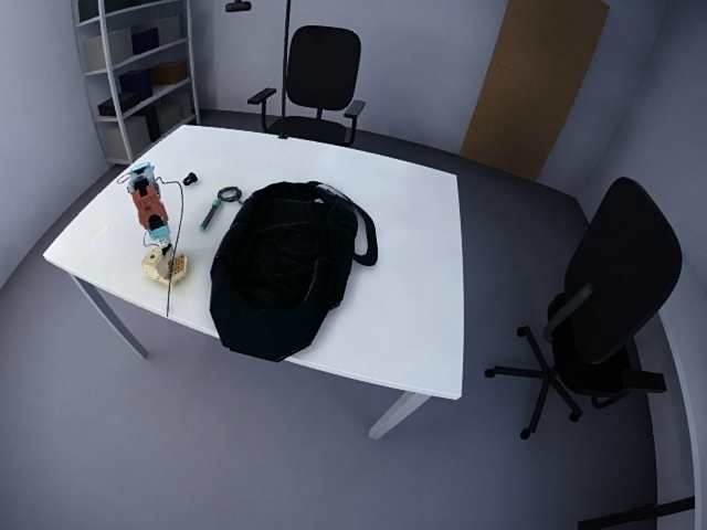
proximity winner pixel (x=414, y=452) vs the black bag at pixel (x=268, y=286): the black bag at pixel (x=268, y=286)
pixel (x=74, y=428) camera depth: 879 millimetres
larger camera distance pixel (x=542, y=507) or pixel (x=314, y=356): pixel (x=542, y=507)
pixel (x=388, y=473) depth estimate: 1054 millimetres
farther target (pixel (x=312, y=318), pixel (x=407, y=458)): pixel (x=407, y=458)
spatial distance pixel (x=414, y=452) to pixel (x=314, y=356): 873 millimetres
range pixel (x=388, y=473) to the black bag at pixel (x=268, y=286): 937 millimetres
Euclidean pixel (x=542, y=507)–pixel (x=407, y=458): 748 millimetres
